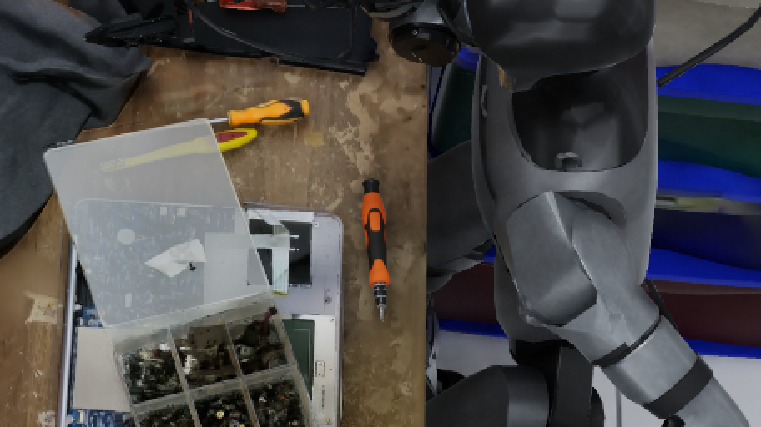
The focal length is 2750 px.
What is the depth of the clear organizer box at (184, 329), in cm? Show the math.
True size: about 14.3 cm
Edges: (113, 353), (273, 300)
Apparent size = sqrt((273 - 113)^2 + (353 - 300)^2) = 169 px
Depth = focal length * true size / apparent size = 2750 * 14.3 / 169 = 232.7 cm
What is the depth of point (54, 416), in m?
2.324
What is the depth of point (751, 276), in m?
3.074
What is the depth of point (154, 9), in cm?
247.3
